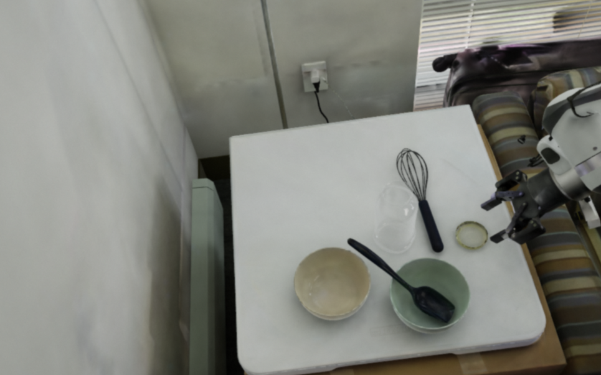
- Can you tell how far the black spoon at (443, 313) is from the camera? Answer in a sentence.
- The photo places the black spoon at (443, 313) at a depth of 3.9 ft.
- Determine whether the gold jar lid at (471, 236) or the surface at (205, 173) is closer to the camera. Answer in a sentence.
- From the camera's viewpoint, the closer of the gold jar lid at (471, 236) and the surface at (205, 173) is the gold jar lid at (471, 236).
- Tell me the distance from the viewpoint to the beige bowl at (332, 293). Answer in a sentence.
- From where the picture was taken, the beige bowl at (332, 293) is about 4.1 ft away.
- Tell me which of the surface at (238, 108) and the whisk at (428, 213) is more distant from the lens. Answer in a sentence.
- Of the surface at (238, 108) and the whisk at (428, 213), the more remote from the camera is the surface at (238, 108).
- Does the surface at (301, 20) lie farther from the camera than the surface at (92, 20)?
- Yes.
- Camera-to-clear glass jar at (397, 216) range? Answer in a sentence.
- The clear glass jar at (397, 216) has a depth from the camera of 3.8 ft.
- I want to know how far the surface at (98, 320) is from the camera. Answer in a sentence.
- Seen from the camera, the surface at (98, 320) lies at a depth of 3.5 ft.
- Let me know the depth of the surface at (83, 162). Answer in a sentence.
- In this image, the depth of the surface at (83, 162) is roughly 3.6 ft.
